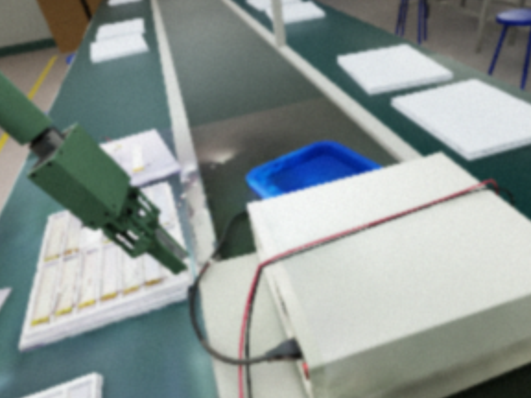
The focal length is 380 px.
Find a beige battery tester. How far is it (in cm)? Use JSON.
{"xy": [482, 255], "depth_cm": 43.7}
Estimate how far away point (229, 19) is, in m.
2.10
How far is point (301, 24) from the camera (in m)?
1.77
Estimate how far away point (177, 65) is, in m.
1.56
